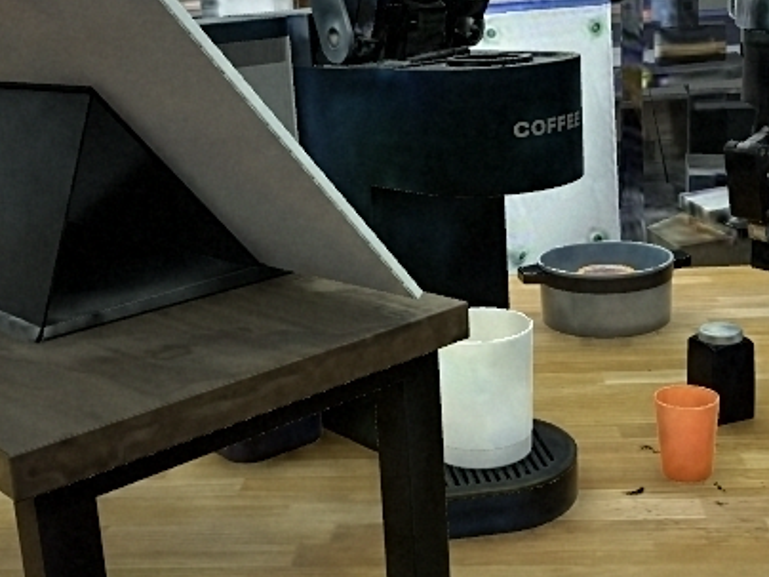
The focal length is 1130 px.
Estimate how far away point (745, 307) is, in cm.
107.2
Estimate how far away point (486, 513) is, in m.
0.670
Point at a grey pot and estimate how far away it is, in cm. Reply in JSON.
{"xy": [575, 296], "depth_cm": 101.0}
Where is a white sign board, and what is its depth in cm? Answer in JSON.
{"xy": [113, 202], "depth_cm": 56.8}
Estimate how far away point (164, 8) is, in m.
0.359
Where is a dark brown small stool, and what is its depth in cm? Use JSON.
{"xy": [157, 376], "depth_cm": 40.3}
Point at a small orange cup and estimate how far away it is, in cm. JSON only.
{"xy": [682, 448], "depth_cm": 71.7}
